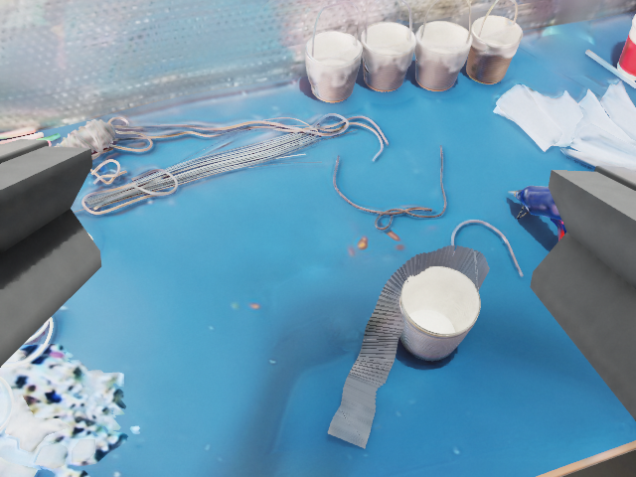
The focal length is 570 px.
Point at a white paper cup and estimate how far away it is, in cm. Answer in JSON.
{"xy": [439, 308], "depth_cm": 58.6}
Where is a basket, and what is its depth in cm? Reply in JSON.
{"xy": [454, 43], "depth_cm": 80.0}
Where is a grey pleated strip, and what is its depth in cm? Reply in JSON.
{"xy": [358, 384], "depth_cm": 54.2}
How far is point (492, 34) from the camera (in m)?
0.816
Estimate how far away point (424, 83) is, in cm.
80.1
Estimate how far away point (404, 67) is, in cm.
77.5
